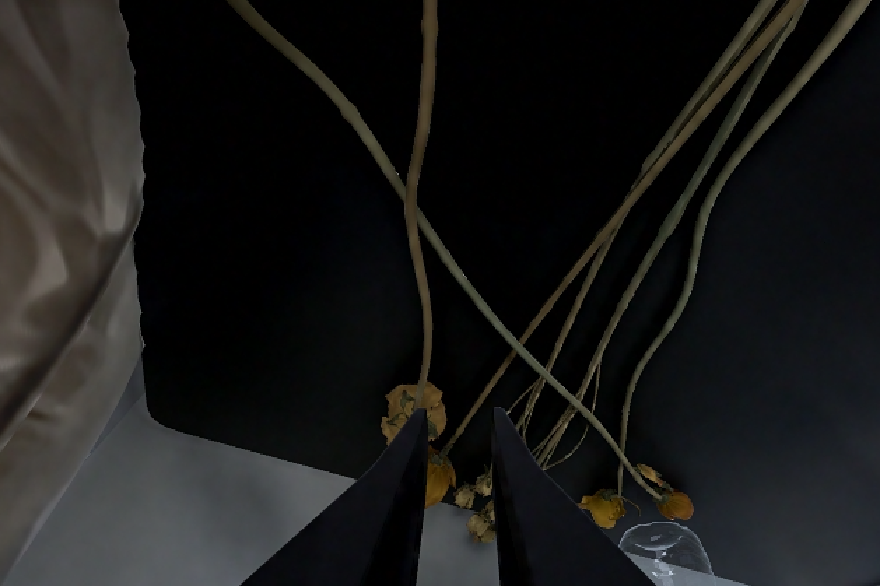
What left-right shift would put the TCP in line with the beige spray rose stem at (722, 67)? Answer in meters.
right 0.085 meters

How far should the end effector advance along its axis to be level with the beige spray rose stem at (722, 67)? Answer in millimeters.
73 millimeters

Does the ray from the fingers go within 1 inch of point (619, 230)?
no

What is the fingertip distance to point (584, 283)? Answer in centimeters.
10.3 centimeters

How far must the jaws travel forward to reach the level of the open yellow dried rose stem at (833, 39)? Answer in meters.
0.072 meters

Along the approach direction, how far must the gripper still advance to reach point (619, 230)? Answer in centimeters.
8.7 centimeters

